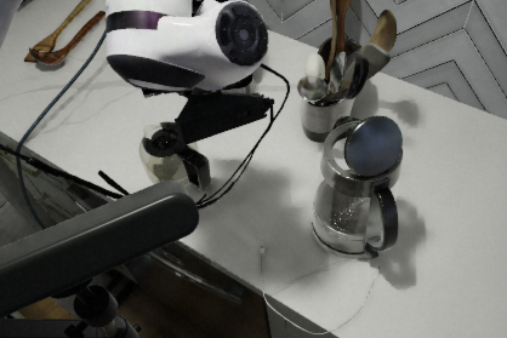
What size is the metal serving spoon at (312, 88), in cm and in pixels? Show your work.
Physical size ≈ 5.3 cm
Edges: (302, 78), (322, 99)
Size in pixels = √((322 − 302)² + (99 − 78)²) = 29 px
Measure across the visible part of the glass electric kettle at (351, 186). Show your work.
Physical size ≈ 13.5 cm
Edges: (316, 184), (397, 189)
Size in pixels = √((397 − 316)² + (189 − 184)²) = 81 px
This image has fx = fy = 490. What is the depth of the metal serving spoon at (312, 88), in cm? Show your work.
Distance = focal length × physical size ÷ size in pixels = 490 × 5.3 ÷ 29 = 89.6 cm
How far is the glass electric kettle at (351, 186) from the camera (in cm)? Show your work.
Distance = focal length × physical size ÷ size in pixels = 490 × 13.5 ÷ 81 = 81.7 cm
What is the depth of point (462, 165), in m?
1.037
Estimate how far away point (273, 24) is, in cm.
129.6
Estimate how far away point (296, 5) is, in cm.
120.1
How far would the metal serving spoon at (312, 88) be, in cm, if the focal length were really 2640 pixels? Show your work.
Distance = focal length × physical size ÷ size in pixels = 2640 × 5.3 ÷ 29 = 482.5 cm
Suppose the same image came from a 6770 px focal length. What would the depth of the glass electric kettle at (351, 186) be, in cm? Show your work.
Distance = focal length × physical size ÷ size in pixels = 6770 × 13.5 ÷ 81 = 1128.3 cm
